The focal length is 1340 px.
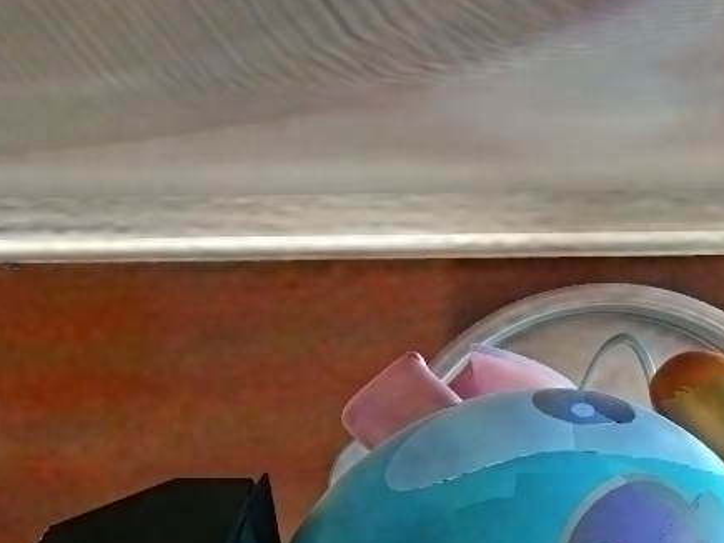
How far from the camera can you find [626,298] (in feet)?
0.591

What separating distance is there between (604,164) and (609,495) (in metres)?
0.088

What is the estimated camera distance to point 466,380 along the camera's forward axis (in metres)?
0.135

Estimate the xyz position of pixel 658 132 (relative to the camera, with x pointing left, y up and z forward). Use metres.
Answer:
(-0.029, 0.014, 0.129)

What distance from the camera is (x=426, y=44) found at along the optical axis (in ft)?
0.317

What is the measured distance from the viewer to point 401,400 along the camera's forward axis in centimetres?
11.9

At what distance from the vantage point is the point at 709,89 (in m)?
0.103

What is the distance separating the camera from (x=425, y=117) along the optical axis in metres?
0.120

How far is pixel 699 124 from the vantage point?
4.84 inches

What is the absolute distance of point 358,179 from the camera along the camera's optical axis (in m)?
0.175

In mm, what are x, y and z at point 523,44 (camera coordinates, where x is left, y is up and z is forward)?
(-11, 15, 90)

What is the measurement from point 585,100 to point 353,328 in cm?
13.3

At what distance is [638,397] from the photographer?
189mm

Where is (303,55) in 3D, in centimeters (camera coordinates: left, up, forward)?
(0.4, 1.7, 11.0)
